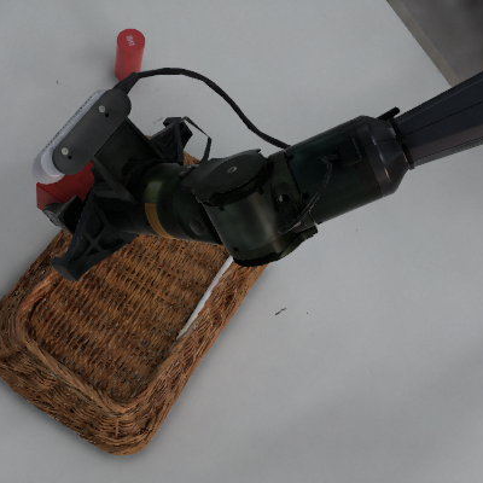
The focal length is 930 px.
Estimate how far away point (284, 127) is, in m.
0.999
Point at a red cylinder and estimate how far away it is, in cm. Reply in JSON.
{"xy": [129, 60], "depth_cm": 95.3}
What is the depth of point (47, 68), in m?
0.989
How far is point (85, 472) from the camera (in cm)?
85.5
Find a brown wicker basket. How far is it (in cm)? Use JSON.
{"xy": [36, 367], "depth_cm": 83.5}
